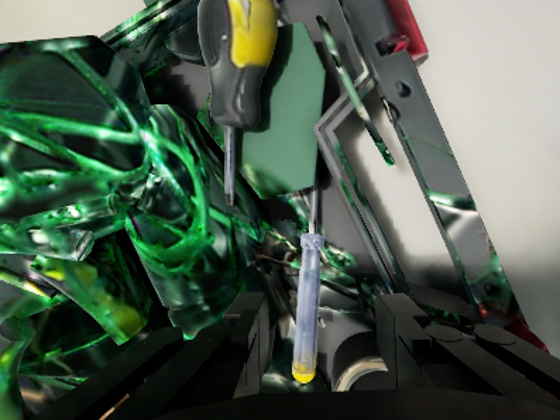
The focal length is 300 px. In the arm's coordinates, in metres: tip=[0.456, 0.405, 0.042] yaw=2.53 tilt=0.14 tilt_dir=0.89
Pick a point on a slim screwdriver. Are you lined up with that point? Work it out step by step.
Slim screwdriver: pixel (313, 247)
Spot straight below the gripper: (315, 241)
Gap right in the picture ≈ 0.000 m
Gap up in the picture ≈ -0.003 m
Picture right, in the arm's axes = (cos(yaw), sin(yaw)) = (cos(2.53), sin(2.53)) = (-0.819, 0.574)
Picture up, in the arm's axes = (-sin(yaw), cos(yaw)) = (-0.574, -0.819)
Move = gap right × picture right + gap up × picture up = 0.000 × (-0.819, 0.574) + (-0.003) × (-0.574, -0.819) = (0.002, 0.002) m
New position = tip + move = (0.456, 0.405) + (0.002, 0.002) = (0.458, 0.407) m
Distance to move = √(0.002² + 0.002²) = 0.003 m
Lined up (within 0.02 m)? 0.003 < 0.02, so yes
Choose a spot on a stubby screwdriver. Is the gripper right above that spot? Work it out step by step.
Stubby screwdriver: pixel (237, 21)
Spot straight below the gripper: (315, 241)
Gap right in the picture ≈ -0.032 m
Gap up in the picture ≈ 0.101 m
Picture right, in the arm's axes = (cos(yaw), sin(yaw)) = (cos(2.53), sin(2.53)) = (-0.819, 0.574)
Picture up, in the arm's axes = (-sin(yaw), cos(yaw)) = (-0.574, -0.819)
Move = gap right × picture right + gap up × picture up = -0.032 × (-0.819, 0.574) + 0.101 × (-0.574, -0.819) = (-0.032, -0.101) m
New position = tip + move = (0.456, 0.405) + (-0.032, -0.101) = (0.424, 0.304) m
Distance to move = √((-0.032)² + (-0.101)²) = 0.106 m
Lined up (within 0.02 m)? 0.106 ≥ 0.02, so no
